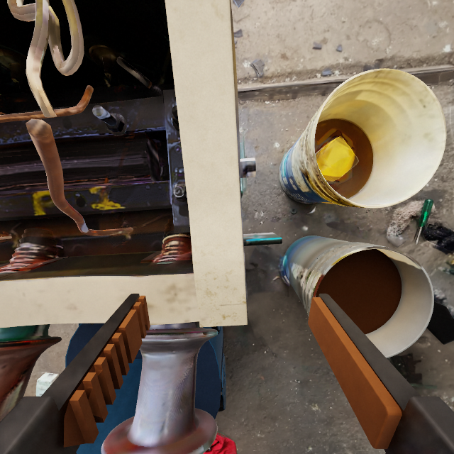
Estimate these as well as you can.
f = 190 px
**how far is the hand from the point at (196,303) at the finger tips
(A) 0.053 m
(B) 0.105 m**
B

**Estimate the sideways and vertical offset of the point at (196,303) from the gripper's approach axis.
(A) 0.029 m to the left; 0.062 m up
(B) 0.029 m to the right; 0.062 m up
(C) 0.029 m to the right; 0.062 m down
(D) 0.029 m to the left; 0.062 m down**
D

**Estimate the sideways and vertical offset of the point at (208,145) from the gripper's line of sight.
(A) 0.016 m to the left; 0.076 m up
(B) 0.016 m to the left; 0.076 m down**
A

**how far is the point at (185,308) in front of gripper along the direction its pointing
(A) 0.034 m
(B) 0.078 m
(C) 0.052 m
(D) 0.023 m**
B

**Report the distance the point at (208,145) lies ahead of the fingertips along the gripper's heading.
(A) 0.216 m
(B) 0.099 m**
B

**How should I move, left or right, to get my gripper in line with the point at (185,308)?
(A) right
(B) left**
B

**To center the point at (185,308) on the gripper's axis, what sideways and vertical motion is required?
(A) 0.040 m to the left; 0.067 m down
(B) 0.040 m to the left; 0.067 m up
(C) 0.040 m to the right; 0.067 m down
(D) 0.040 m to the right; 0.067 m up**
A

